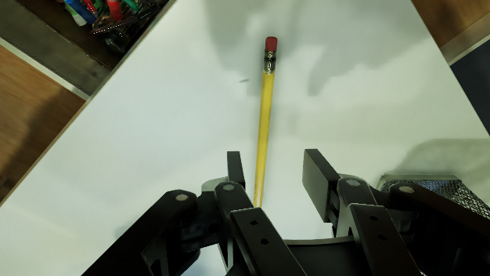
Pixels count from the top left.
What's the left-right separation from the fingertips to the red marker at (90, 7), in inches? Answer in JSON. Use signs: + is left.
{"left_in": 8.9}
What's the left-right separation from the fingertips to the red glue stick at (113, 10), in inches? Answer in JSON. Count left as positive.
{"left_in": 7.5}
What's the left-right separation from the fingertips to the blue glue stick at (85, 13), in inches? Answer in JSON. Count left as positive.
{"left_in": 9.2}
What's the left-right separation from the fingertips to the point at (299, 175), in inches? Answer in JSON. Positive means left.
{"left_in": -1.6}
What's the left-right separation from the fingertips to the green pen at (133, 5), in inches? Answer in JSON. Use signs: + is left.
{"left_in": 6.2}
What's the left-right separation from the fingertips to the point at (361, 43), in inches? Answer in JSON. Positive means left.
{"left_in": -2.4}
